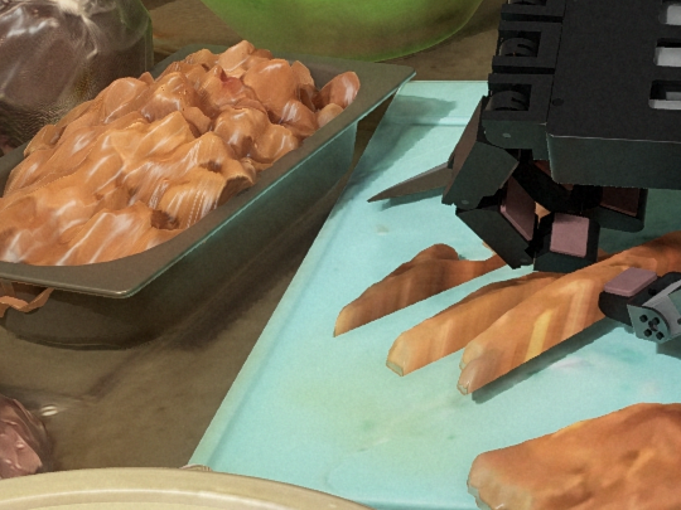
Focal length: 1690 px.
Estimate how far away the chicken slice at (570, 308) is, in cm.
87.5
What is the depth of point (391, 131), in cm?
114.2
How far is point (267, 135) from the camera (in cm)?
99.3
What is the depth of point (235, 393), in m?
0.855
